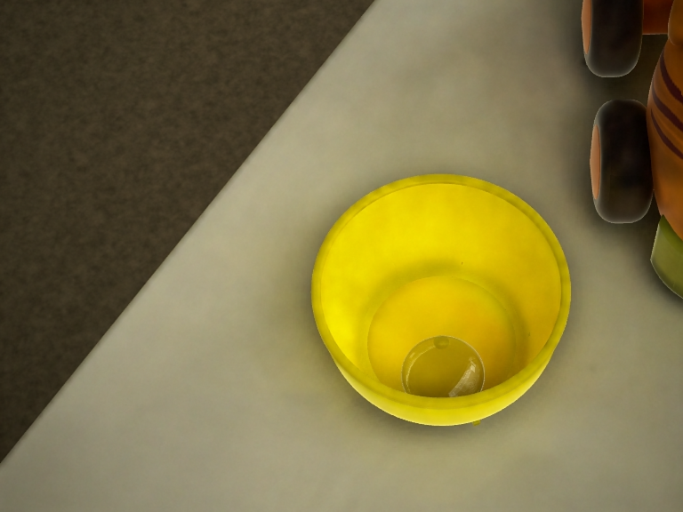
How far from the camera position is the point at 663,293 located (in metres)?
0.42

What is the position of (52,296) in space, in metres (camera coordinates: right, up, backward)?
(-0.235, -0.033, -1.401)

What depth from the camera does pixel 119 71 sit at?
1.49 m

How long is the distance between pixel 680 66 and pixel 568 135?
0.197ft

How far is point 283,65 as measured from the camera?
1.49m

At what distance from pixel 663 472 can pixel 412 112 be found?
0.12 meters

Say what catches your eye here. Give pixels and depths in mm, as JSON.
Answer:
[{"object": "yellow cup", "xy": [497, 268], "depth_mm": 421}]

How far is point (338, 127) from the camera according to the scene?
1.477ft

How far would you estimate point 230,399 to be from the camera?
1.372ft

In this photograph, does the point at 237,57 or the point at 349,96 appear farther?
the point at 237,57

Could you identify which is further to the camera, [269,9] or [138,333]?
[269,9]

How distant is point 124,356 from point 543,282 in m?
0.10

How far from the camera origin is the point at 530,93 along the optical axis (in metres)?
0.45

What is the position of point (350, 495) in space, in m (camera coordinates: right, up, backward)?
(0.002, -0.057, -0.406)

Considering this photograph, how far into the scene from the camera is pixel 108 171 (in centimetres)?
145.0

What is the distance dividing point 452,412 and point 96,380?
95 mm

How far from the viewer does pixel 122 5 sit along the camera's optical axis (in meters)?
1.52

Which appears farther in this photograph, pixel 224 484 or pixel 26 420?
pixel 26 420
